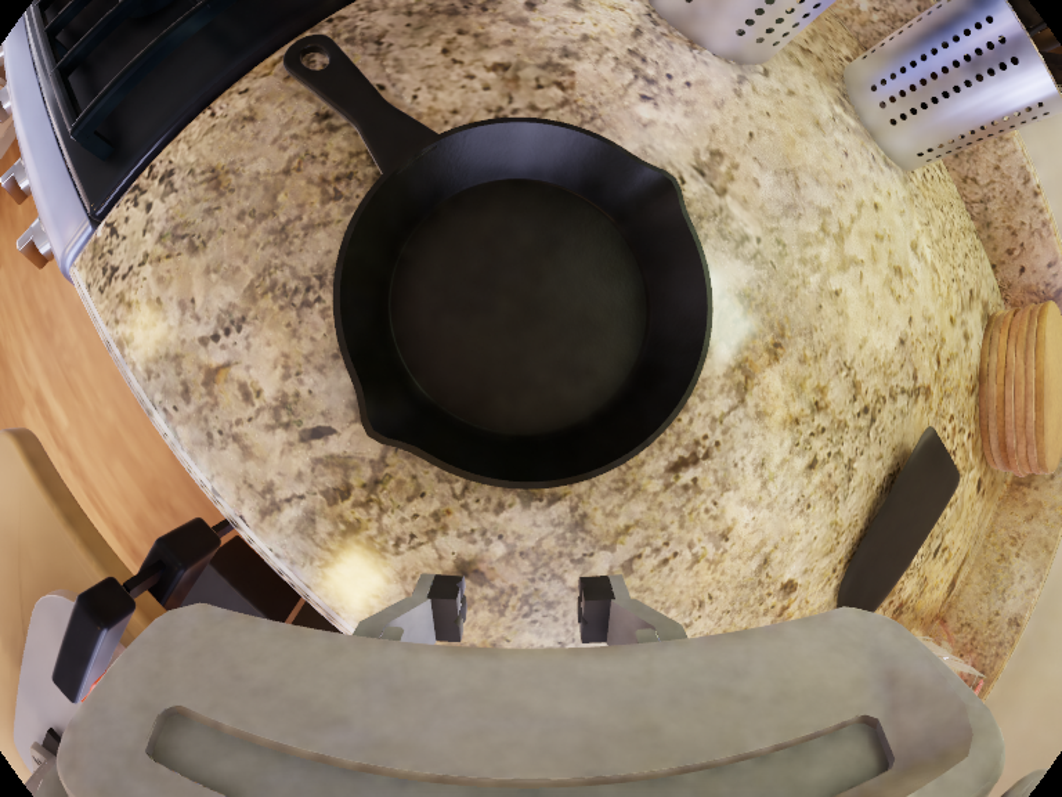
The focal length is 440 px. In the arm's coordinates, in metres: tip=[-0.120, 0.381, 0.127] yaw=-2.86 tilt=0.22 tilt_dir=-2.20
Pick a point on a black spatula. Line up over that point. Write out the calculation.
Black spatula: at (910, 525)
Spot straight below the gripper: (503, 537)
Offset right in the picture ≈ 0.307 m
Offset up in the picture ≈ -0.034 m (measured parallel to the ground, though from here the point appears above the landing spot)
Picture right, in the arm's axes = (cos(yaw), sin(yaw)) = (cos(-2.86), sin(-2.86)) = (-0.961, -0.278)
Picture up, in the arm's axes = (-sin(yaw), cos(yaw)) = (0.278, -0.961)
Move = offset right · picture right + offset up · picture up = 0.307 · (-0.961, -0.278) + (-0.034) · (0.278, -0.961) = (-0.304, -0.053) m
Target = tip + move = (-0.120, 0.381) + (-0.304, -0.053) = (-0.424, 0.328) m
Distance to move = √((-0.304)² + (-0.053)²) = 0.309 m
Lined up before the move (within 0.02 m)? 0.309 ≥ 0.02, so no
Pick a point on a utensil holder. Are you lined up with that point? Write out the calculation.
Utensil holder: at (869, 97)
Spot straight below the gripper: (503, 537)
Offset right in the picture ≈ 0.288 m
Offset up in the picture ≈ 0.307 m
Picture right, in the arm's axes = (cos(yaw), sin(yaw)) = (cos(-2.86), sin(-2.86)) = (-0.961, -0.278)
Picture up, in the arm's axes = (-sin(yaw), cos(yaw)) = (0.278, -0.961)
Move = offset right · picture right + offset up · picture up = 0.288 · (-0.961, -0.278) + 0.307 · (0.278, -0.961) = (-0.191, -0.375) m
Target = tip + move = (-0.120, 0.381) + (-0.191, -0.375) = (-0.311, 0.006) m
Distance to move = √((-0.191)² + (-0.375)²) = 0.421 m
Lined up (within 0.02 m)? 0.421 ≥ 0.02, so no
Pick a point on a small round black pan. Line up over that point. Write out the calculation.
Small round black pan: at (546, 253)
Spot straight below the gripper: (503, 537)
Offset right in the picture ≈ 0.020 m
Offset up in the picture ≈ 0.131 m
Picture right, in the arm's axes = (cos(yaw), sin(yaw)) = (cos(-2.86), sin(-2.86)) = (-0.961, -0.278)
Picture up, in the arm's axes = (-sin(yaw), cos(yaw)) = (0.278, -0.961)
Move = offset right · picture right + offset up · picture up = 0.020 · (-0.961, -0.278) + 0.131 · (0.278, -0.961) = (0.017, -0.131) m
Target = tip + move = (-0.120, 0.381) + (0.017, -0.131) = (-0.103, 0.250) m
Distance to move = √(0.017² + (-0.131)²) = 0.132 m
Lined up before the move (within 0.02 m)? 0.132 ≥ 0.02, so no
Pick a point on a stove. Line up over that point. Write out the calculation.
Stove: at (105, 147)
Spot straight below the gripper: (503, 537)
Offset right in the picture ≈ -0.239 m
Offset up in the picture ≈ 0.212 m
Picture right, in the arm's axes = (cos(yaw), sin(yaw)) = (cos(-2.86), sin(-2.86)) = (-0.961, -0.278)
Picture up, in the arm's axes = (-sin(yaw), cos(yaw)) = (0.278, -0.961)
Move = offset right · picture right + offset up · picture up = -0.239 · (-0.961, -0.278) + 0.212 · (0.278, -0.961) = (0.289, -0.137) m
Target = tip + move = (-0.120, 0.381) + (0.289, -0.137) = (0.169, 0.244) m
Distance to move = √(0.289² + (-0.137)²) = 0.320 m
Lined up before the move (within 0.02 m)? 0.320 ≥ 0.02, so no
